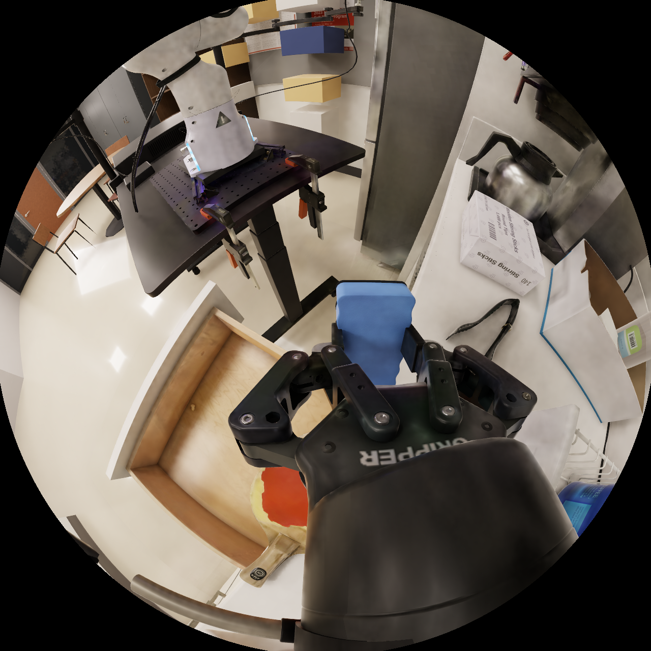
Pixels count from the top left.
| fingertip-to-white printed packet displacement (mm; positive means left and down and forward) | -242, -93, 145 |
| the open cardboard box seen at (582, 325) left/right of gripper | right |
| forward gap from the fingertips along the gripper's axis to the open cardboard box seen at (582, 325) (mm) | 19 |
